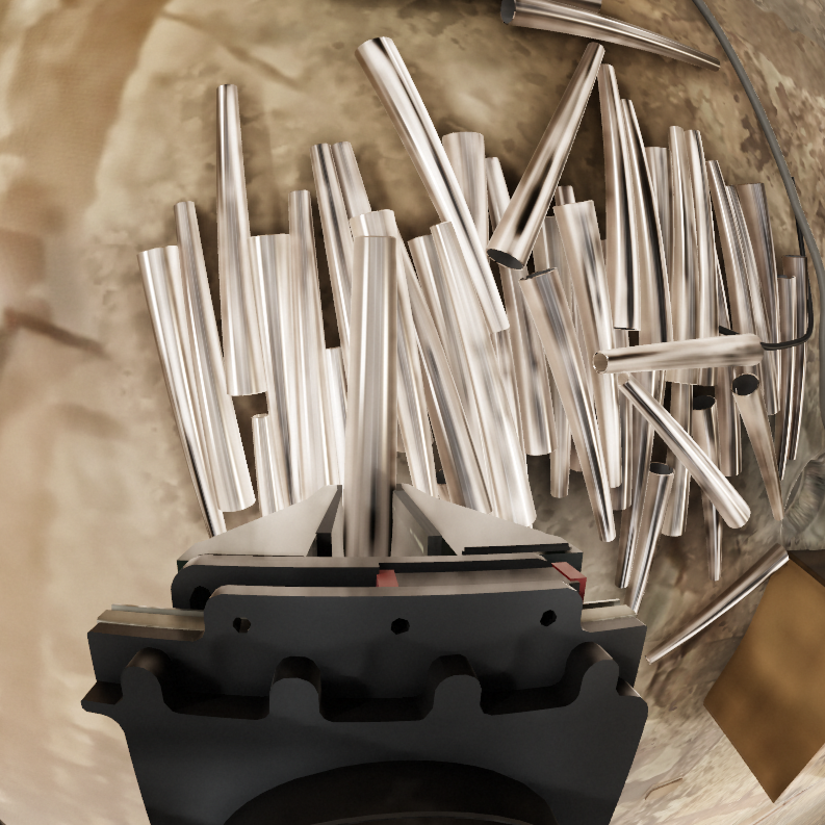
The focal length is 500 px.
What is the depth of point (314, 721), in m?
0.056
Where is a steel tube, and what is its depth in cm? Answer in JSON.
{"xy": [691, 626], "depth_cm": 33.1}
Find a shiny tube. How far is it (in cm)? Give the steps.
Position in the image: (375, 443)
Edge pixels: (347, 395), (397, 397)
Apparent size = √((397 − 347)² + (397 − 395)²) = 50 px
Physical size ≈ 1.3 cm
Depth = focal length × physical size ÷ apparent size = 500 × 1.3 ÷ 50 = 13.0 cm
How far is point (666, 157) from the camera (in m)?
0.200
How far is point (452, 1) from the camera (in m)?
0.184
